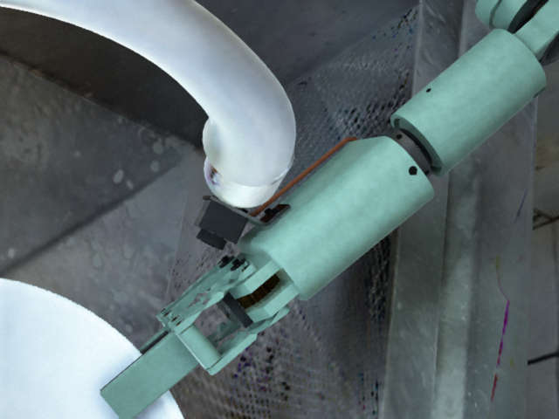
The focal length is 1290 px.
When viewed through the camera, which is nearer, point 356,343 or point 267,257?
point 267,257

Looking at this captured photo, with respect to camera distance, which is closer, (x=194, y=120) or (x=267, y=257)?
(x=267, y=257)

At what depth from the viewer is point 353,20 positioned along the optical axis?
95.7 cm

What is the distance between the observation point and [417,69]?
2.959ft

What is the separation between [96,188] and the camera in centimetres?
108.5

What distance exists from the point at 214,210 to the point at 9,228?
365 millimetres

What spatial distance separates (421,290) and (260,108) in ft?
1.785

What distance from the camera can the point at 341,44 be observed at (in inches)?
38.83

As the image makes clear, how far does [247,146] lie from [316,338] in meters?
0.566

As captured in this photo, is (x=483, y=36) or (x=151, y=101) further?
(x=151, y=101)

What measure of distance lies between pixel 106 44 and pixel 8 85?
98mm

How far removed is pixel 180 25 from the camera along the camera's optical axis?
272 millimetres

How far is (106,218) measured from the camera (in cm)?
108.1

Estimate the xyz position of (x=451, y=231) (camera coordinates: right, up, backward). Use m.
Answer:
(0.115, -0.015, -0.865)

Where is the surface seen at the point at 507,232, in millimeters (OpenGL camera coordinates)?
(157, -16, -886)

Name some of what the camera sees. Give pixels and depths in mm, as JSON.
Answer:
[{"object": "tap spout", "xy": [191, 38], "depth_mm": 275}]

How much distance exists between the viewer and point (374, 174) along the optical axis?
693 mm

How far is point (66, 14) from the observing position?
256 mm
